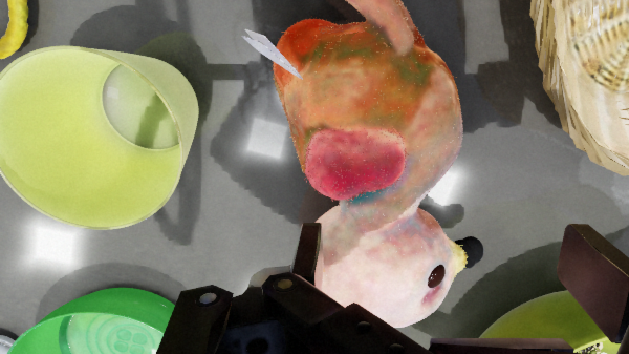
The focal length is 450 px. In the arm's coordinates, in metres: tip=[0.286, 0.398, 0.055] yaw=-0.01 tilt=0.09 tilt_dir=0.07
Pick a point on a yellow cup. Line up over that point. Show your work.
Yellow cup: at (98, 106)
Where the gripper would land: (404, 181)
Offset right in the image ≈ -0.164 m
Offset up in the image ≈ 0.030 m
Image right, in the arm's axes = (cos(yaw), sin(yaw)) = (cos(-0.01), sin(-0.01)) = (1.000, -0.010)
Image up, in the arm's axes = (-sin(yaw), cos(yaw)) = (0.010, 1.000)
Move = offset right × image right + offset up × image up = -0.164 × (1.000, -0.010) + 0.030 × (0.010, 1.000) = (-0.164, 0.032) m
Goal = tip + move = (0.286, 0.398) + (-0.164, 0.032) = (0.122, 0.430) m
Length of the move = √((-0.164)² + 0.032²) = 0.167 m
Lined up to begin with (within 0.02 m)? 0.167 ≥ 0.02, so no
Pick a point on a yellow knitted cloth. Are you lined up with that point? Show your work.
Yellow knitted cloth: at (16, 38)
Where the gripper would land: (404, 181)
Offset right in the image ≈ -0.194 m
Offset up in the image ≈ 0.067 m
Image right, in the arm's axes = (cos(yaw), sin(yaw)) = (cos(-0.01), sin(-0.01)) = (1.000, -0.010)
Image up, in the arm's axes = (-sin(yaw), cos(yaw)) = (0.010, 1.000)
Move = offset right × image right + offset up × image up = -0.194 × (1.000, -0.010) + 0.067 × (0.010, 1.000) = (-0.193, 0.069) m
Goal = tip + move = (0.286, 0.398) + (-0.193, 0.069) = (0.093, 0.467) m
Length of the move = √((-0.193)² + 0.069²) = 0.205 m
Lined up (within 0.02 m)? 0.205 ≥ 0.02, so no
